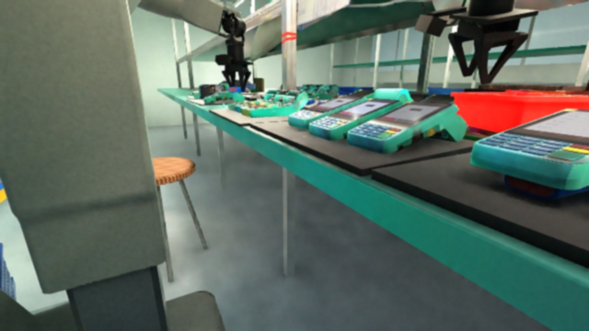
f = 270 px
In the actual world, the grey metal post located at (285, 44) is how far from the teal payment terminal located at (557, 147)? 0.914 m
In the actual world, the stool located at (170, 171) is how far from point (358, 204)? 1.097 m
In the actual world, point (268, 321) is how far from point (117, 85)? 0.990 m
In the actual world, point (39, 51) is how far from point (138, 160)? 0.154 m
